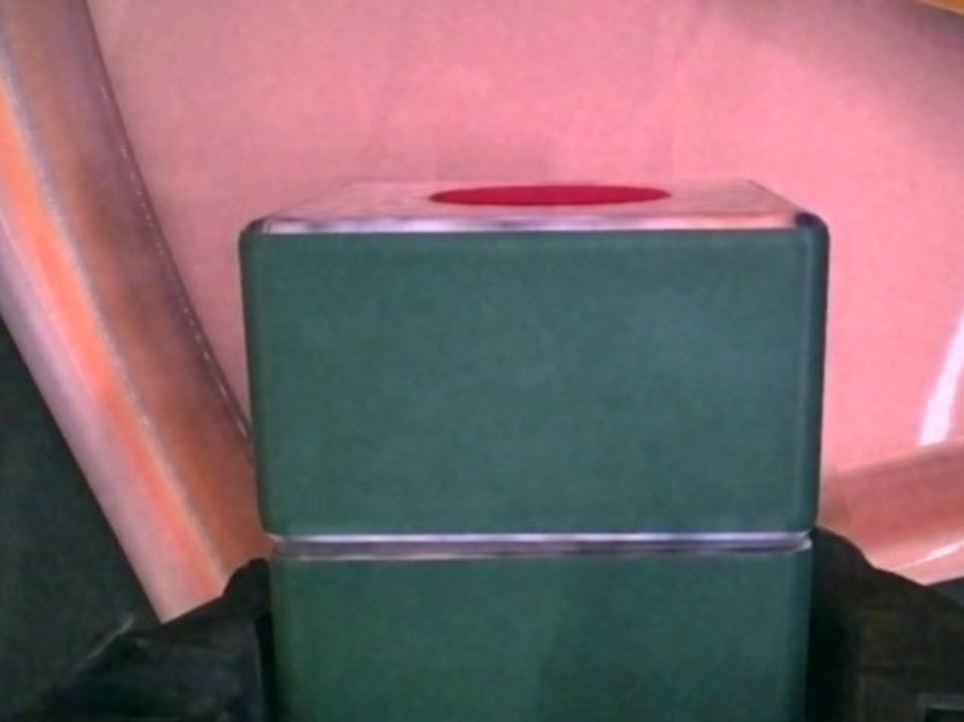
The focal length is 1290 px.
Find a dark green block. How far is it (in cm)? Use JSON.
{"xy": [627, 320], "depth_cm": 8.1}
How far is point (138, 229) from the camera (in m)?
0.157
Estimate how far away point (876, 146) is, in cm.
15.6
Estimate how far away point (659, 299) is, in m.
0.080
